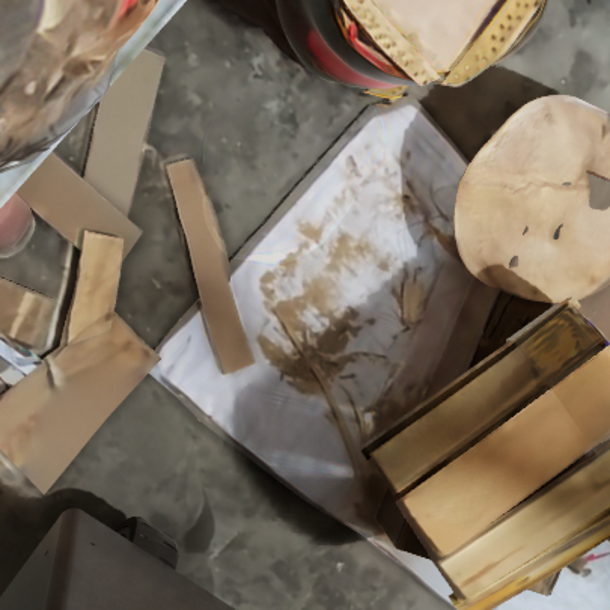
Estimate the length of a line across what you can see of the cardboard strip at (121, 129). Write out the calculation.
True span ≈ 4.7 cm
Endpoints: (94, 123), (147, 135)
Span in the image = √((147 − 94)² + (135 − 123)²) = 54 px
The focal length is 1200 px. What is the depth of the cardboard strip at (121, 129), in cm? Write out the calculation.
Depth = focal length × true span / span in the image = 1200 × 4.7 / 54 = 104.4 cm
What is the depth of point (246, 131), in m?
1.100
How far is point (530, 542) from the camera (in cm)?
92.9
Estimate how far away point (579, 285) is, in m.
1.066
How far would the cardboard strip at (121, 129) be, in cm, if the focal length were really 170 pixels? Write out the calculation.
Depth = focal length × true span / span in the image = 170 × 4.7 / 54 = 14.8 cm
